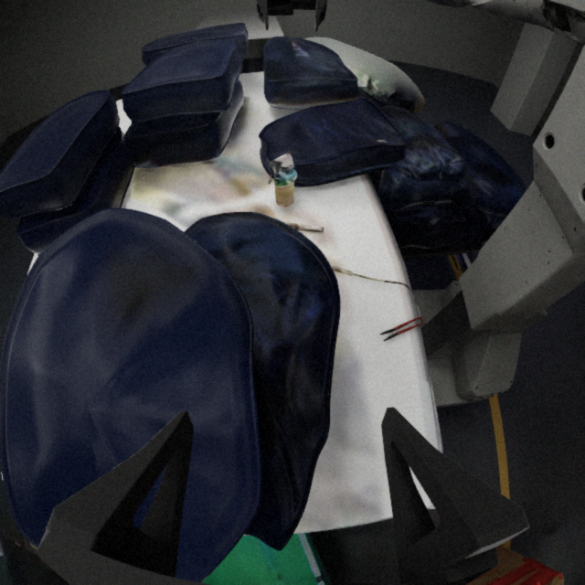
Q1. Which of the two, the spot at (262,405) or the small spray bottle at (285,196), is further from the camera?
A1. small spray bottle at (285,196)

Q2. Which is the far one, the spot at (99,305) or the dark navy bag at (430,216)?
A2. dark navy bag at (430,216)

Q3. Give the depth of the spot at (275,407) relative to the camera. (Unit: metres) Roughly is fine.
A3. 0.29

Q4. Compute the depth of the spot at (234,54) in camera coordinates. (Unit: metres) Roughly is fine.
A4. 0.72

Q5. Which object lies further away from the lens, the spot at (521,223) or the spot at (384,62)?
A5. spot at (384,62)

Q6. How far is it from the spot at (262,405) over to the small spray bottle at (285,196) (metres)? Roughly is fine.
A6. 0.54

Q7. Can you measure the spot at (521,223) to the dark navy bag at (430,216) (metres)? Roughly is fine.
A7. 0.30

